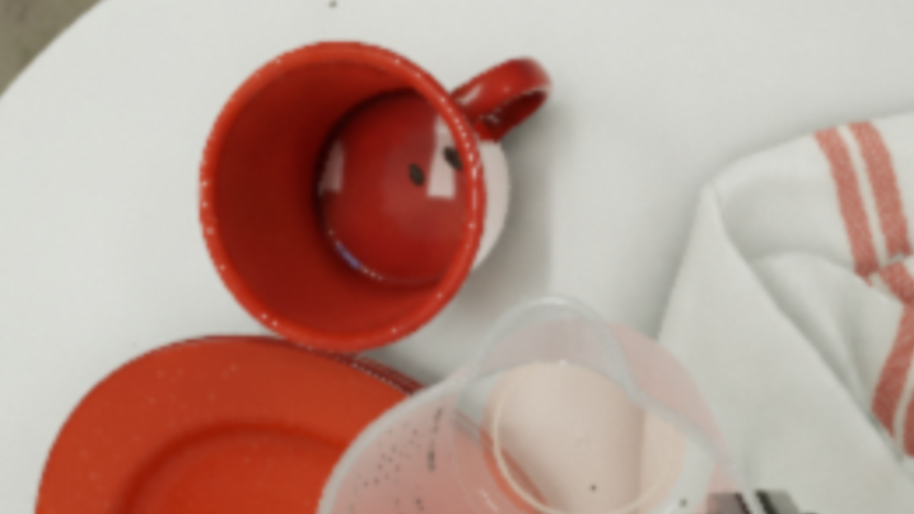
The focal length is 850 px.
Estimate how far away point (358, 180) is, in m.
0.32
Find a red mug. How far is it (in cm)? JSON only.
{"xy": [267, 211], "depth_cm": 28.1}
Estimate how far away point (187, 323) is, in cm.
33.6
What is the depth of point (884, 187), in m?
0.30
